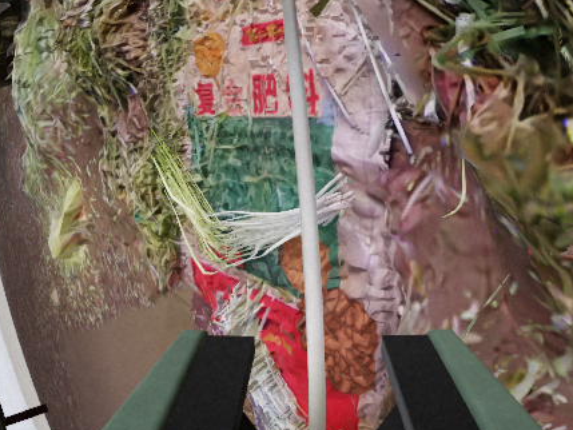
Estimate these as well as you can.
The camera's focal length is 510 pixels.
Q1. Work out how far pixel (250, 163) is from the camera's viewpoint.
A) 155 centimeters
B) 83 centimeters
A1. B)

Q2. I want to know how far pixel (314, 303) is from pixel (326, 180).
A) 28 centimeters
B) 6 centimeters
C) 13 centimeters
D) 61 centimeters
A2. D)

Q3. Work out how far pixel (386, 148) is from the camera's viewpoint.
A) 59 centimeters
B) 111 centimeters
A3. A)

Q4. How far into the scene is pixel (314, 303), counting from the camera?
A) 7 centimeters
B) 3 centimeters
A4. A)

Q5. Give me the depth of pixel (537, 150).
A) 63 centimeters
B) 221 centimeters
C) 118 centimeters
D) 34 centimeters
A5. D)

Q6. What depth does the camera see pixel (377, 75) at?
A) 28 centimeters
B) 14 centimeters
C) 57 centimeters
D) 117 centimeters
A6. C)

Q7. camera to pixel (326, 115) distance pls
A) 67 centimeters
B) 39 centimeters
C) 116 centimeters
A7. A)

